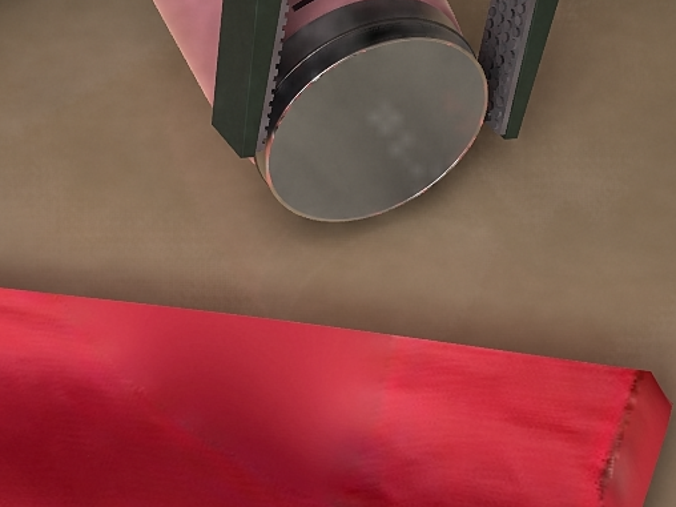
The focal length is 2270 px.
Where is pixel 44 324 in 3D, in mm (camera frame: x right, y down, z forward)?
(-90, 22, 700)

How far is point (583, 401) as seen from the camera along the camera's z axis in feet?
2.210

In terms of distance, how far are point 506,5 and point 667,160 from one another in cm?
8.2

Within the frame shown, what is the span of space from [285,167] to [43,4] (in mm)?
132

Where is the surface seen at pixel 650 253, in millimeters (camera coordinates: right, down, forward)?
(101, 0, 734)

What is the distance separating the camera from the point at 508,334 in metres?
0.715

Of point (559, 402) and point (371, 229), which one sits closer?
point (559, 402)

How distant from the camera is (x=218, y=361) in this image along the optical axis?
2.248 feet

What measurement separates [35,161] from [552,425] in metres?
0.212

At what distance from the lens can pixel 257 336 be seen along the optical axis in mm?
692

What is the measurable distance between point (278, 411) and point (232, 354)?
28 millimetres

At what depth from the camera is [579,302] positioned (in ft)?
2.369

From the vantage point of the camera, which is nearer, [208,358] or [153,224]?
[208,358]

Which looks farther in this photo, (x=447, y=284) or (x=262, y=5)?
(x=447, y=284)

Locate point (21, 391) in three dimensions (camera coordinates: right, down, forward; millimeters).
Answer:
(-95, 41, 681)

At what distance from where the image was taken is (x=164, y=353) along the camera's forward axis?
68.9cm

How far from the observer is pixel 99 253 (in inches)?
29.30

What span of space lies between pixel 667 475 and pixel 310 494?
11.1 centimetres

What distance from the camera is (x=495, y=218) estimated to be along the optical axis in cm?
74.6

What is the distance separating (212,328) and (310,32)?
0.312 ft

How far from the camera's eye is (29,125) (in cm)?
78.3
